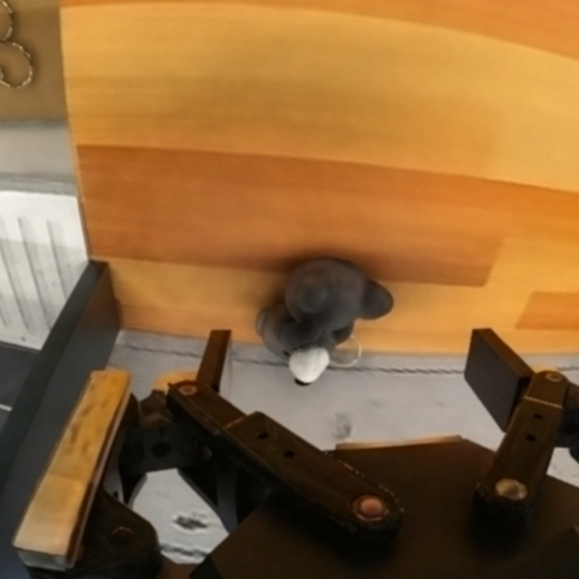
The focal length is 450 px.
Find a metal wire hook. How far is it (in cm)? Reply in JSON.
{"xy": [9, 11], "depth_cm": 22.8}
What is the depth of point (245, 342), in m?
0.244
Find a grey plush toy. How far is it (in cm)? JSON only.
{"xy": [307, 328], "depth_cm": 19.1}
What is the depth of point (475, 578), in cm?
3.3
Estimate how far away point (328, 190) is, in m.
0.191
